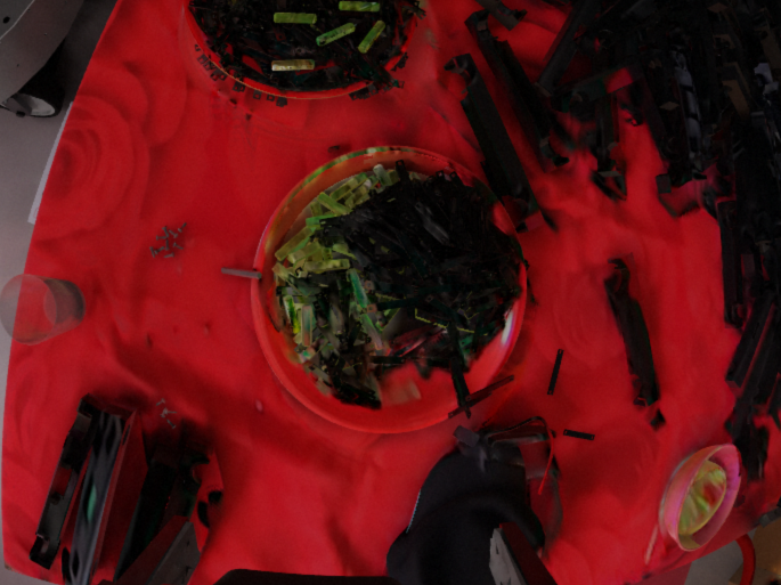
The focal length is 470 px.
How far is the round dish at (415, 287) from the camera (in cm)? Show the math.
Actual size ~ 26.6 cm
Edges: (370, 432), (406, 146)
Size in the image = sqrt((406 - 370)**2 + (432 - 146)**2) = 288 px
Depth = focal length * actual size / size in the image = 470 * 26.6 / 288 = 43.4 cm
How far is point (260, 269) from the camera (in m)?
0.387
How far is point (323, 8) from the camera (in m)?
0.405
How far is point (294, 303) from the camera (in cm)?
40.1
